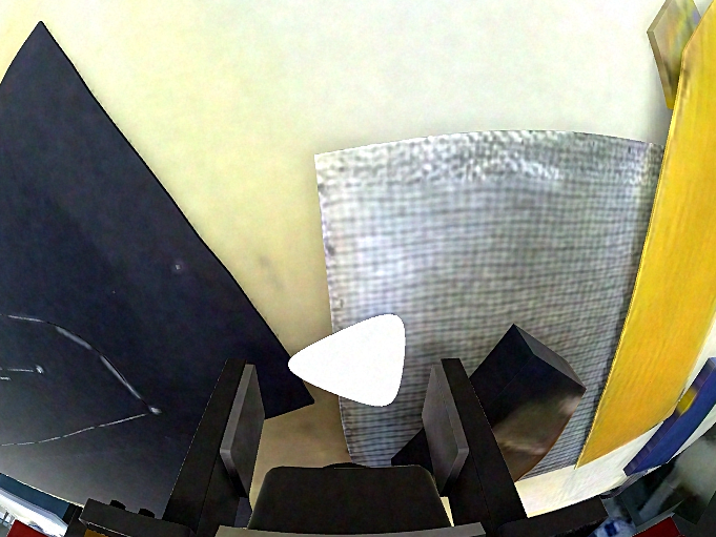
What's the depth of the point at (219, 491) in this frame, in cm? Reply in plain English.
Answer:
7.5cm from the camera.
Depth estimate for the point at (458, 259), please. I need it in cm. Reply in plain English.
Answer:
Approximately 12.1cm.
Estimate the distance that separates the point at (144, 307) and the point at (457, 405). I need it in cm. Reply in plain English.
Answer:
Roughly 11.9cm in a straight line.
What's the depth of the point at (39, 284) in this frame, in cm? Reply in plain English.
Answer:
The point at (39, 284) sits about 11.8cm away.
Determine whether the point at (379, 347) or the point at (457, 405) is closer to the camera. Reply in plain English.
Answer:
The point at (457, 405).
